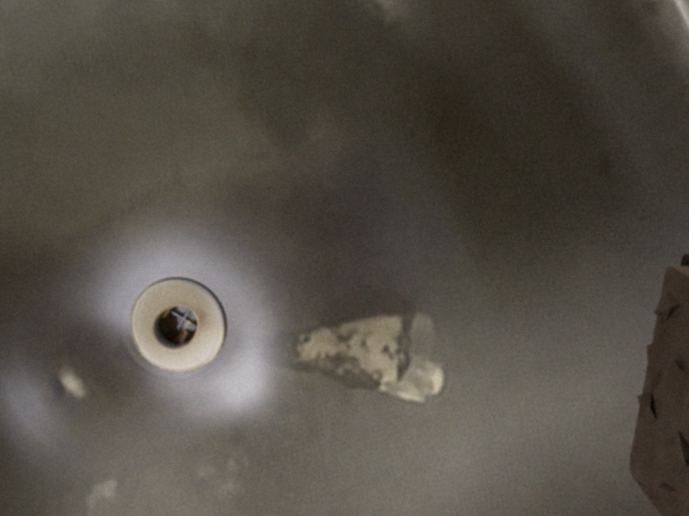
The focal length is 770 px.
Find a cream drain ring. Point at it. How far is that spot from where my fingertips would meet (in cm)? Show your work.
Where the fingertips would meet: at (306, 372), depth ≈ 8.2 cm
Cream drain ring: at (172, 331), depth ≈ 48.4 cm
Ahead = object depth - fingertip depth = 48.4 - 8.2 = 40.2 cm
Right of the fingertips ≈ -9.0 cm
Down from the fingertips ≈ 0.0 cm
Distance = √(ahead² + right² + down²) = √(40.2² + (-9.0)² + 0.0²) = 41.2 cm
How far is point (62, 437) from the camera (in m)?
0.459
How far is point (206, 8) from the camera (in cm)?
37.3
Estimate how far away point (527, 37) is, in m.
0.313
